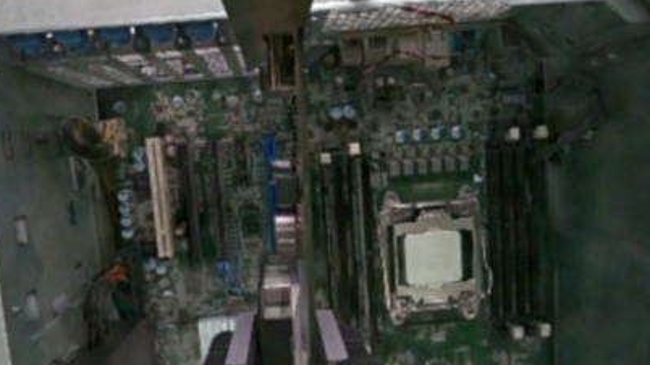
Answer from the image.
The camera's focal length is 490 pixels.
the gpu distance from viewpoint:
0.098 meters
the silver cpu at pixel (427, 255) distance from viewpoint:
0.364 meters
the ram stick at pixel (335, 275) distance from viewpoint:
0.338 meters
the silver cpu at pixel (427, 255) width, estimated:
0.045 meters
